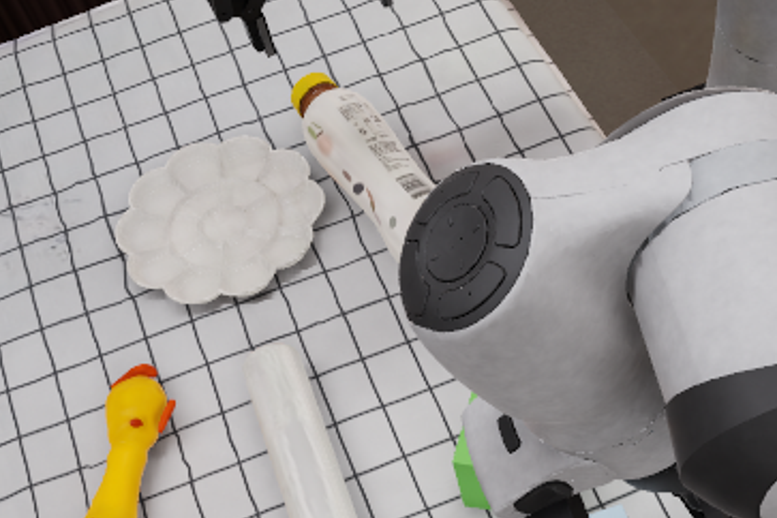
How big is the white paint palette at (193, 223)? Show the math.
True size ≈ 18.0 cm
Edge pixels: (115, 237), (325, 202)
Size in the image = √((325 − 115)² + (237 − 202)²) = 213 px
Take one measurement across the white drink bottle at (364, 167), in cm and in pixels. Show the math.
True size ≈ 5.8 cm
Edge pixels: (341, 186), (398, 141)
Size in the image = √((398 − 341)² + (186 − 141)²) = 73 px
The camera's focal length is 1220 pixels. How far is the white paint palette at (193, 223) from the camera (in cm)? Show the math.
Distance from the camera = focal length × true size ÷ size in the image = 1220 × 18.0 ÷ 213 = 103.1 cm
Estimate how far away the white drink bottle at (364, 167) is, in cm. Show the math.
Distance from the camera = focal length × true size ÷ size in the image = 1220 × 5.8 ÷ 73 = 96.9 cm
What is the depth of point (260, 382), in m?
0.896
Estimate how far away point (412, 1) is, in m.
1.144
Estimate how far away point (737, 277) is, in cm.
43.7
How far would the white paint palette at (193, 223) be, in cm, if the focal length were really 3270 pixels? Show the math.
Distance from the camera = focal length × true size ÷ size in the image = 3270 × 18.0 ÷ 213 = 276.3 cm
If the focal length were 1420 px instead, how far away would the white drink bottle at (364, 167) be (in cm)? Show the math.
Distance from the camera = focal length × true size ÷ size in the image = 1420 × 5.8 ÷ 73 = 112.8 cm
